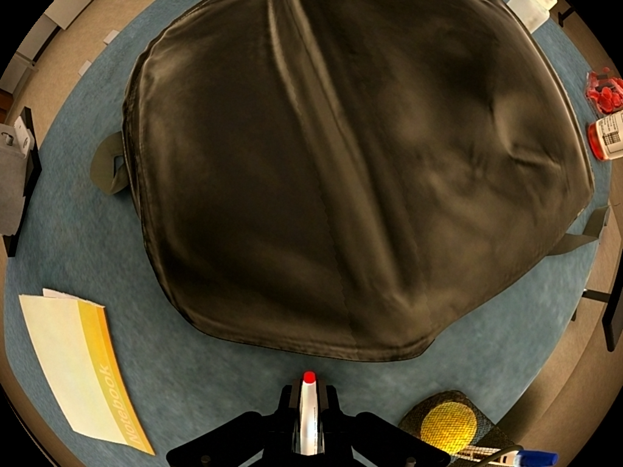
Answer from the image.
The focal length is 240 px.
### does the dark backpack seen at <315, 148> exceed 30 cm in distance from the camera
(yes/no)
No

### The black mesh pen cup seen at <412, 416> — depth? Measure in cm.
16.1 cm

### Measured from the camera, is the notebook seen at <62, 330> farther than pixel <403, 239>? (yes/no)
Yes

